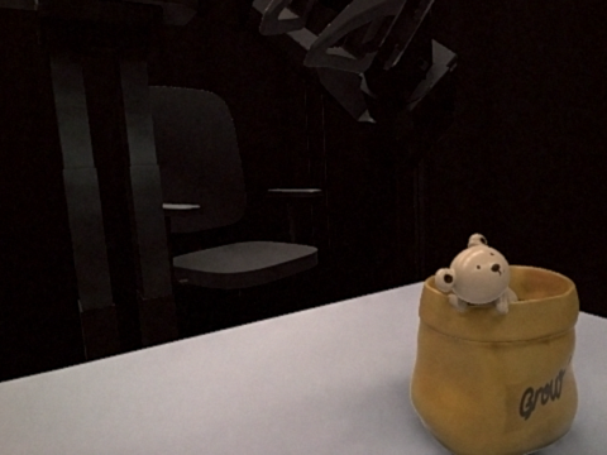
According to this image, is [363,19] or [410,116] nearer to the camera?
[363,19]

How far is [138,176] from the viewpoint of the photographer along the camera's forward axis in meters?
0.80

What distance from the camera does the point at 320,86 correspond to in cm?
70.7

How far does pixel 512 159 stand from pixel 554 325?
5.139 ft

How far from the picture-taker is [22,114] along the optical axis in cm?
190.6

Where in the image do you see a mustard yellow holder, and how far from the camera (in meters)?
(498, 353), 0.206 meters

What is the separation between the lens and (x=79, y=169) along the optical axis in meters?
0.76

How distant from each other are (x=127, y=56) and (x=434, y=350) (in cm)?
73.0

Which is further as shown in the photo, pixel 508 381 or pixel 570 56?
pixel 570 56

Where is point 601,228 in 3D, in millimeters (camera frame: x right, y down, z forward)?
(911, 2, 1366)

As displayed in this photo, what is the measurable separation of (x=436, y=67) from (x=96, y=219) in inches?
22.33

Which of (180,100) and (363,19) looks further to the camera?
(180,100)

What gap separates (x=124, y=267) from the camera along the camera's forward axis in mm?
2093

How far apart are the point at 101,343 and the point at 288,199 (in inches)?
48.60

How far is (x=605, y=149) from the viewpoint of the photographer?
1.33m

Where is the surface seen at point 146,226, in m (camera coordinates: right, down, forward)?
(-0.262, -0.001, 0.816)

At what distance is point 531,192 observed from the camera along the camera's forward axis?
1561mm

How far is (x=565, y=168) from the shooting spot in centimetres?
142.9
